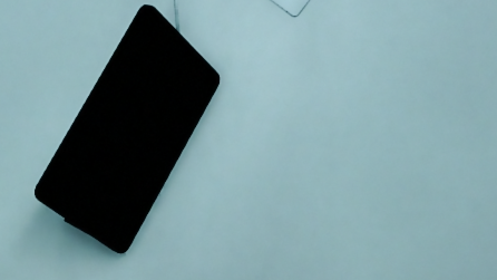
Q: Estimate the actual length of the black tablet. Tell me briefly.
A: That's around 23.2cm.
